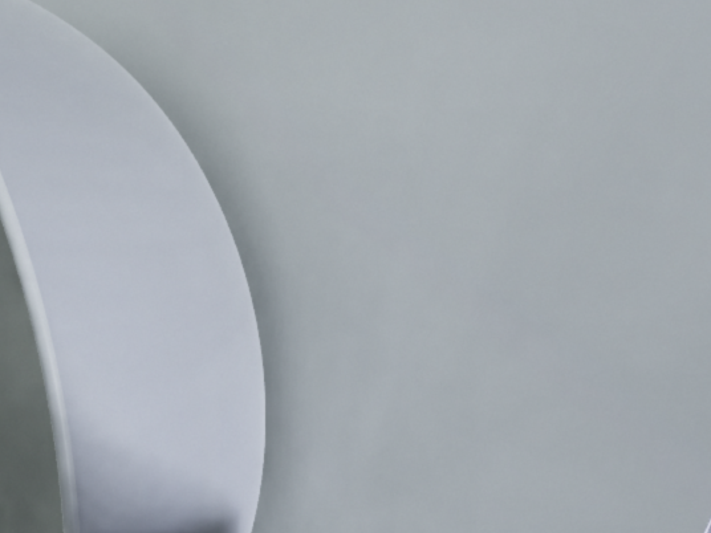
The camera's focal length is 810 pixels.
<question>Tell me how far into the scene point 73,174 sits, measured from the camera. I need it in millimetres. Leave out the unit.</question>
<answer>103</answer>
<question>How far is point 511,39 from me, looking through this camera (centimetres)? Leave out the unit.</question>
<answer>12.7</answer>
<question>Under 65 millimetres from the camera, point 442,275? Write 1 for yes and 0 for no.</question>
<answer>0</answer>
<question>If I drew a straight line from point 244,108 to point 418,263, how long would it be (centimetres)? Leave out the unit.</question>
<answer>4.7</answer>
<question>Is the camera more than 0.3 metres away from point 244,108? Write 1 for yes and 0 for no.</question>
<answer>0</answer>
